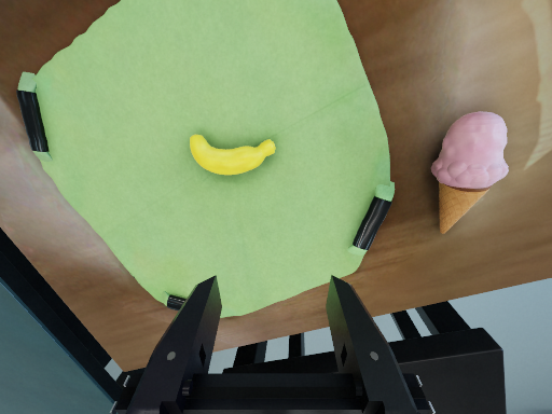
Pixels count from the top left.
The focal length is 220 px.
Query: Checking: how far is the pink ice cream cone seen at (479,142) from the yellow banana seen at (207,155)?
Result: 194 mm
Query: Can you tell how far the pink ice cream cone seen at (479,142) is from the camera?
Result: 148 mm
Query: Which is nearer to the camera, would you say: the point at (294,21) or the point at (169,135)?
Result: The point at (294,21)
